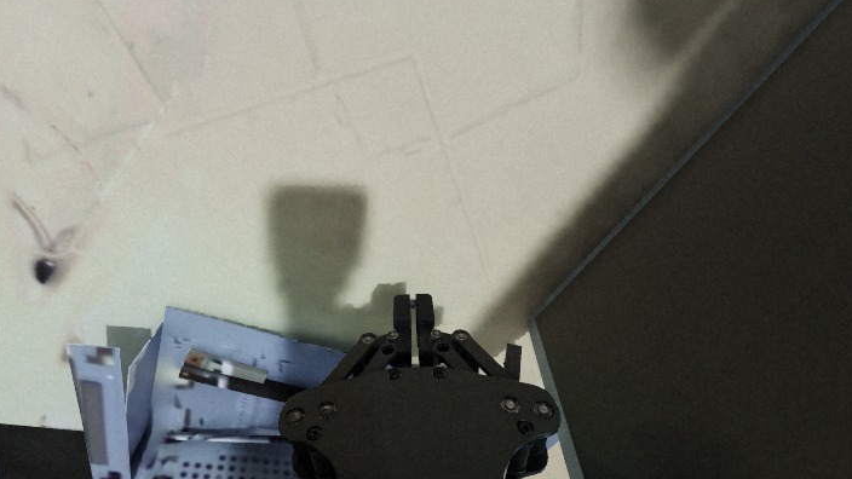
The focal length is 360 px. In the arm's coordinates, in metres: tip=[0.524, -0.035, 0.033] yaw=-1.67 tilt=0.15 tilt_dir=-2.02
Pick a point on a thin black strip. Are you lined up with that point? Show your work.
Thin black strip: at (235, 370)
Where the gripper would land: (401, 262)
Offset right in the picture ≈ -0.110 m
Offset up in the picture ≈ -0.060 m
Picture right, in the arm's axes = (cos(yaw), sin(yaw)) = (cos(-1.67), sin(-1.67)) = (-0.099, -0.995)
Picture up, in the arm's axes = (-sin(yaw), cos(yaw)) = (0.995, -0.099)
Move = offset right * picture right + offset up * picture up = -0.110 * (-0.099, -0.995) + (-0.060) * (0.995, -0.099) = (-0.049, 0.115) m
Goal = tip + move = (0.524, -0.035) + (-0.049, 0.115) = (0.475, 0.080) m
Length of the move = sqrt((-0.049)^2 + 0.115^2) = 0.125 m
Lined up (within 0.02 m)? 0.125 >= 0.02, so no
